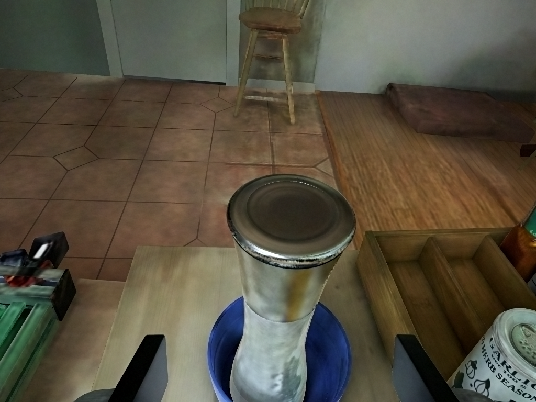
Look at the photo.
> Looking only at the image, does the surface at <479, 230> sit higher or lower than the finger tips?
higher
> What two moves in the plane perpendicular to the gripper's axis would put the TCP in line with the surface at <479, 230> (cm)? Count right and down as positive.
[21.8, 3.1]
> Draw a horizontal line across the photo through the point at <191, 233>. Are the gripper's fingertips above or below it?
below
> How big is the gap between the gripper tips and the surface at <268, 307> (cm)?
4.5
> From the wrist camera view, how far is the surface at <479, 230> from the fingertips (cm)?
32.6
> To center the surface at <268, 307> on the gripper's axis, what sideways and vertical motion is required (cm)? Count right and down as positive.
[-0.4, 1.1]
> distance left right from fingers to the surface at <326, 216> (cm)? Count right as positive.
2.4
